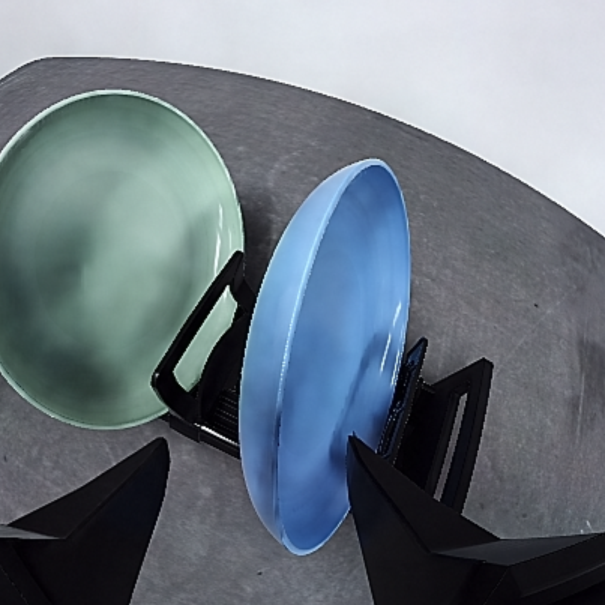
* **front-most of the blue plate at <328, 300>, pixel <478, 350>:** blue plate at <328, 300>
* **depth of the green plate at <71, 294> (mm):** 178
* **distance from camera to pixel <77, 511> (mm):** 59
